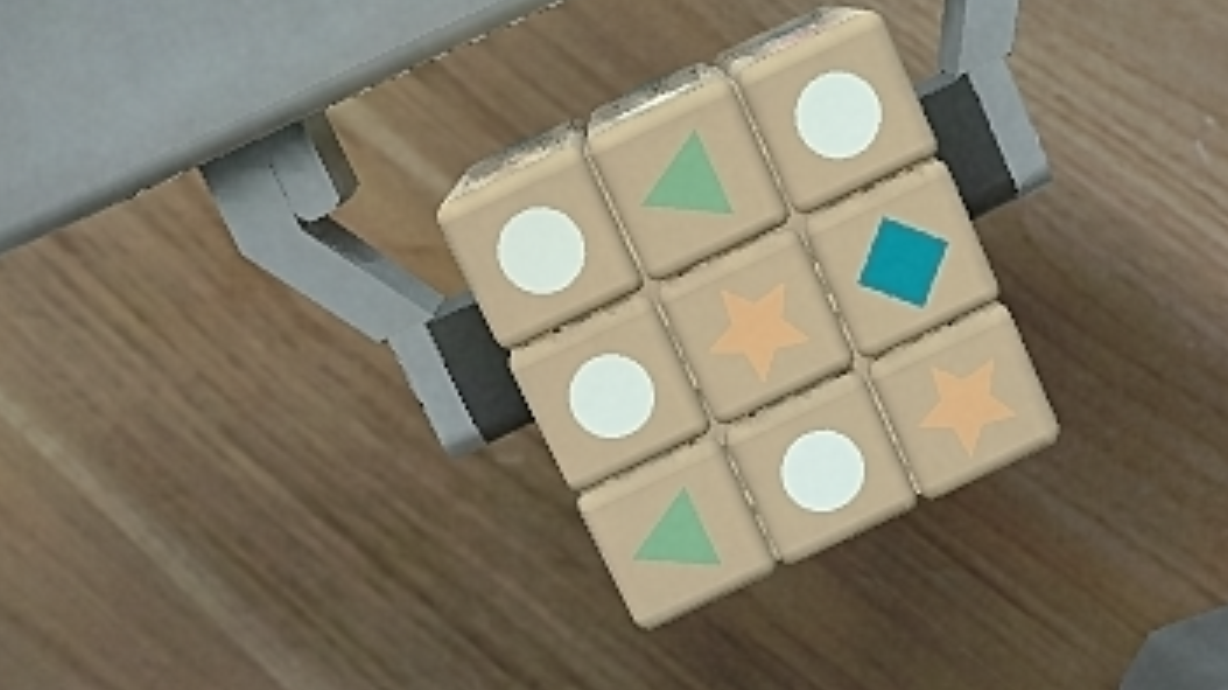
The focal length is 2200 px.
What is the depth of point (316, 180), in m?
0.267
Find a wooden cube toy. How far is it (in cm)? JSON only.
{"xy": [806, 295], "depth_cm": 25.7}
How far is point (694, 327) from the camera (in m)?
0.256
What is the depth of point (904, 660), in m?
0.458
